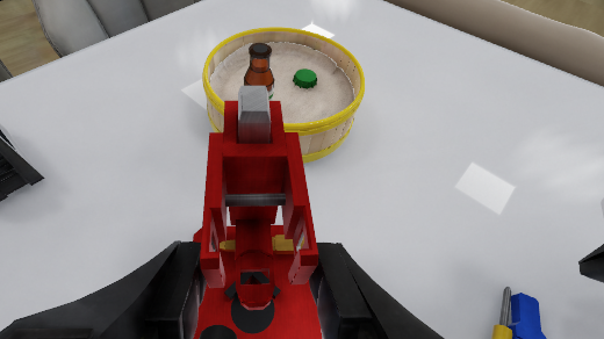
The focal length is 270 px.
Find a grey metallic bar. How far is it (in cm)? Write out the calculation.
Pixel: (257, 117)
Edge pixels: (254, 86), (254, 143)
Size in pixels = 143 - 86 = 57 px
True size ~ 2.5 cm
Distance = focal length * true size / size in pixels = 270 * 2.5 / 57 = 11.8 cm
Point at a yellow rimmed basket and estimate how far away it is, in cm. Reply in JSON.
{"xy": [316, 145], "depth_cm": 33.2}
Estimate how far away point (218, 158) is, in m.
0.118
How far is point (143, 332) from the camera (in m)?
0.073
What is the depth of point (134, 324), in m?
0.067
